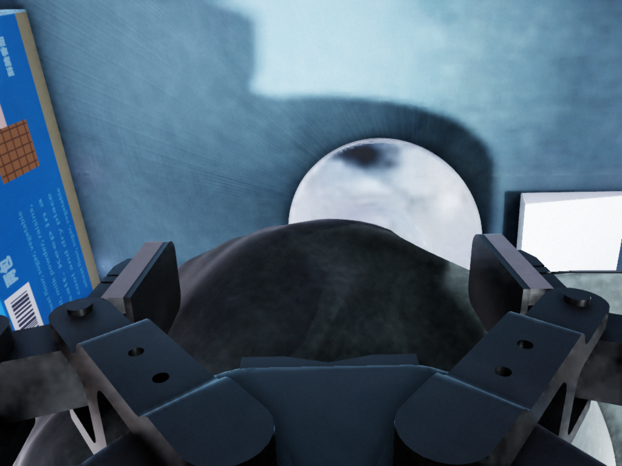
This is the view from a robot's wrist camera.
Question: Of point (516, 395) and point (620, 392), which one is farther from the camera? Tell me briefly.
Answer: Point (620, 392) is the farther one.

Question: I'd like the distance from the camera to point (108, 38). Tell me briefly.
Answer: That's 33.6 centimetres.

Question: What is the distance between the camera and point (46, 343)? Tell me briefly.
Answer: Somewhere near 10.4 centimetres.

